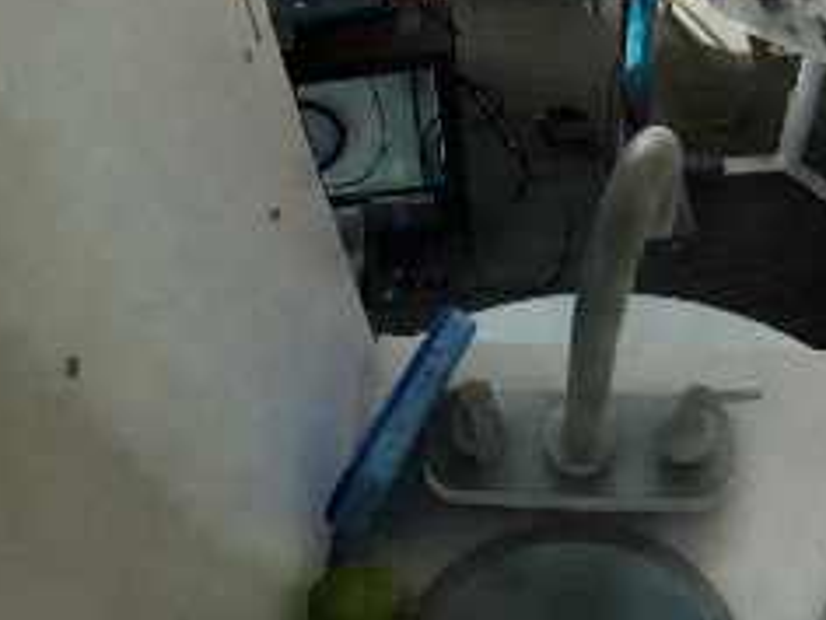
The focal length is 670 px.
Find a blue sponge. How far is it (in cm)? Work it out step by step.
Pixel: (418, 397)
Opposite edges: (338, 528), (462, 311)
Size in pixels = √((462 - 338)² + (528 - 311)²) = 250 px
True size ≈ 11.8 cm
Depth = focal length × true size / size in pixels = 670 × 11.8 / 250 = 31.6 cm
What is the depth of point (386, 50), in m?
1.451
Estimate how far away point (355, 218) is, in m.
1.832
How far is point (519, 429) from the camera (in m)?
0.330
